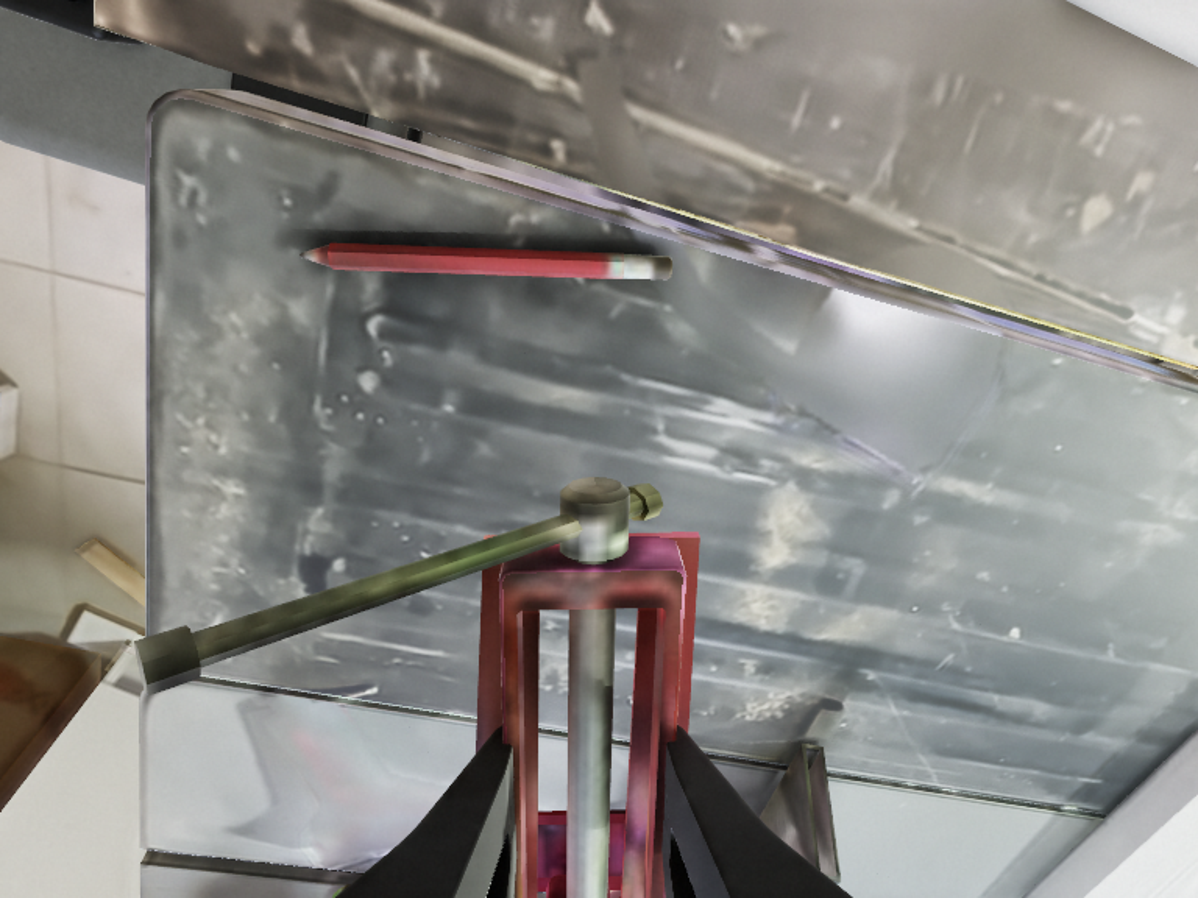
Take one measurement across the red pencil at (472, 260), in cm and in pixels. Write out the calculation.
True size ≈ 11.9 cm
Endpoints: (299, 254), (672, 268)
Apparent size = √((672 - 299)² + (268 - 254)²) = 373 px
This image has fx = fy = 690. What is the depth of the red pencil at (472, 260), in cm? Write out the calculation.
Distance from the camera = focal length · true size / apparent size = 690 · 11.9 / 373 = 22.0 cm
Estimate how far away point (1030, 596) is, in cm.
31.4
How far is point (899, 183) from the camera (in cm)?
22.6
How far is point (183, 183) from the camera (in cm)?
21.5
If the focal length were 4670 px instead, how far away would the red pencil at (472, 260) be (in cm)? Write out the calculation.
Distance from the camera = focal length · true size / apparent size = 4670 · 11.9 / 373 = 149.0 cm
